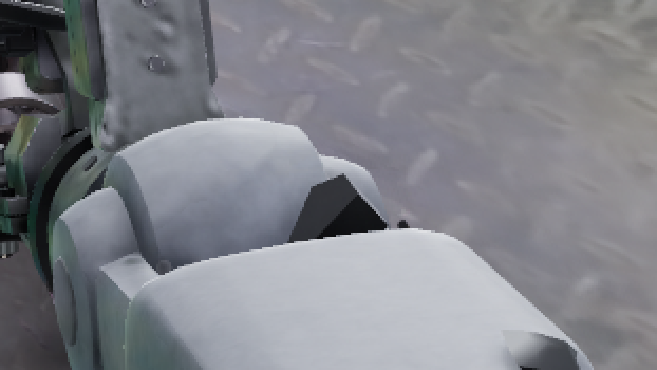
Operator: In the actual world, the spot at (370, 75) is how far from the spot at (146, 284)? Give it in m.
Robot: 0.52
Operator: In the actual world, the spot at (83, 242) is how far from the spot at (476, 267)? Give it in m.
Robot: 0.14
Operator: In the actual world, the spot at (70, 75) is how far from the spot at (317, 335)? Give it in m.
Robot: 0.32
Operator: Camera-to-spot at (317, 335) range? Give it in m.
Robot: 1.09
